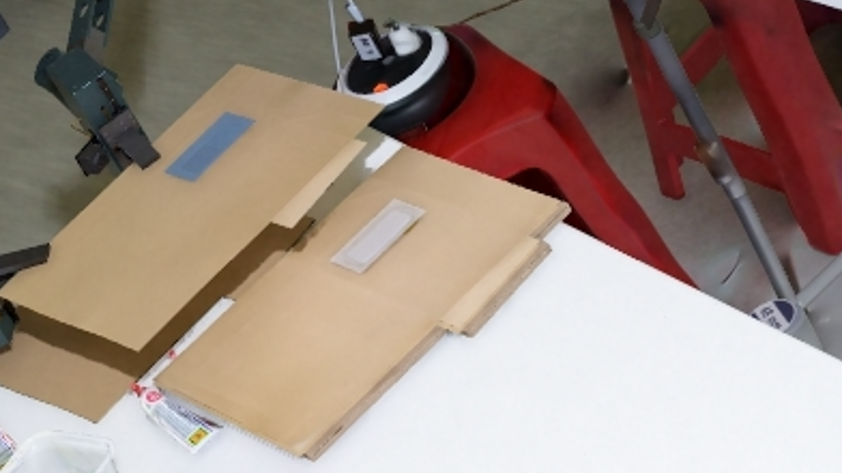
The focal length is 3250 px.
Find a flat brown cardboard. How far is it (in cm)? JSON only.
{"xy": [263, 175], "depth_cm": 321.5}
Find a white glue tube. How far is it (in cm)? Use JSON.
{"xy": [155, 407], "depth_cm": 314.7}
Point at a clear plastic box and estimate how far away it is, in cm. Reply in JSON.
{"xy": [48, 459], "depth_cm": 315.0}
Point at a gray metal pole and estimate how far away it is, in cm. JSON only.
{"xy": [660, 50], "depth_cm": 377.5}
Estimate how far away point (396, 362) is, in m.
3.037
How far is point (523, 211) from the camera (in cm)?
312.3
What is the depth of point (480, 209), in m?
3.159
